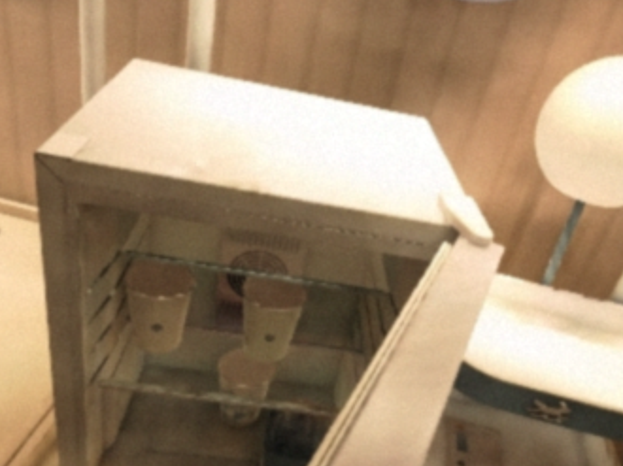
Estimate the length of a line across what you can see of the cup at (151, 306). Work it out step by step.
Physical size ≈ 6.1 cm
Edge pixels: (128, 303), (186, 312)
Apparent size = √((186 - 128)² + (312 - 303)²) = 59 px
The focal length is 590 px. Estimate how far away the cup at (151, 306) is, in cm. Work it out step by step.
Depth = focal length · physical size / apparent size = 590 · 6.1 / 59 = 61.0 cm
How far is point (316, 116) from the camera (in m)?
0.688
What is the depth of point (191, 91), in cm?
66.3
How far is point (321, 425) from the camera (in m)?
0.707
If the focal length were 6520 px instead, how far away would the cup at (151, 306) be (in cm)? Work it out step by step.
Depth = focal length · physical size / apparent size = 6520 · 6.1 / 59 = 674.1 cm
